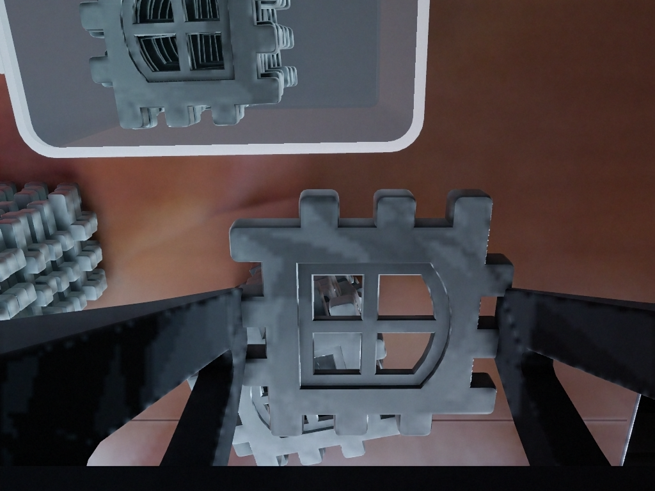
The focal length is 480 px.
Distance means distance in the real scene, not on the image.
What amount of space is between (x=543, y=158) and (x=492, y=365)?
0.343ft

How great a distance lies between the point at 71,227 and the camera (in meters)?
0.20

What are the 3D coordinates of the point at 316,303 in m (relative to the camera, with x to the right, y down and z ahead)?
(-0.003, 0.017, 0.141)

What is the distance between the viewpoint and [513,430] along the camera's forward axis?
25.6cm

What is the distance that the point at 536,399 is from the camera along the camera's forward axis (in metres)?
0.08

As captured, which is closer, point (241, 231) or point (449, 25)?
point (241, 231)

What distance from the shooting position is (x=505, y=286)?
9.2cm

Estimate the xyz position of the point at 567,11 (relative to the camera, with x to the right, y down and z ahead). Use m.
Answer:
(0.093, -0.091, 0.187)

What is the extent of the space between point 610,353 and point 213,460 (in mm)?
58

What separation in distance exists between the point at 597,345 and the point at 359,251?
0.136ft

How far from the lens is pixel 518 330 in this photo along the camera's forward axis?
86 millimetres

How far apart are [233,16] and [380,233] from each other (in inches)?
3.29

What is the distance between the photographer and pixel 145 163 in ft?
0.68

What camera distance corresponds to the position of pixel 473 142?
0.20m

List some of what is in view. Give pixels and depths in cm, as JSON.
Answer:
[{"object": "grey tile", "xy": [46, 219], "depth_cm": 19.4}, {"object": "grey grid block", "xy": [424, 245], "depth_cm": 8.9}]

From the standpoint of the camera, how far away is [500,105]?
199 mm

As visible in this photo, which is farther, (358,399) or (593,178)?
(593,178)

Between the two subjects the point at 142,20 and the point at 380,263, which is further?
the point at 142,20
